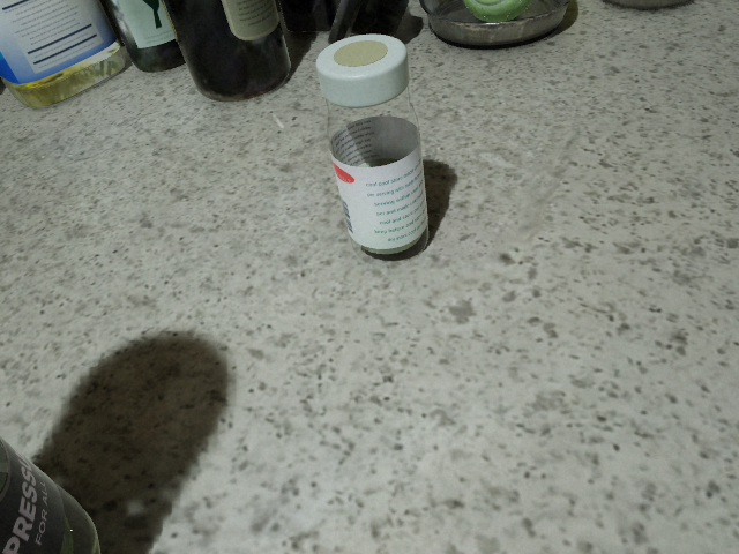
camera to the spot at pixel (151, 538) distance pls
9.5 in.
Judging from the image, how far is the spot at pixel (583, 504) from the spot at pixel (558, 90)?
12.1 in.
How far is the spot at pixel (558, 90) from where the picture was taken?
16.9 in.
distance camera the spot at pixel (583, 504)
8.9 in.
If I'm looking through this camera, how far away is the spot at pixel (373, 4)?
18.8 in.
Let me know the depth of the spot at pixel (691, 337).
10.6 in.
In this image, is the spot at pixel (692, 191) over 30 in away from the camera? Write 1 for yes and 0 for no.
0
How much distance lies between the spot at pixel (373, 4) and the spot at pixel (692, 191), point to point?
11.4 in.
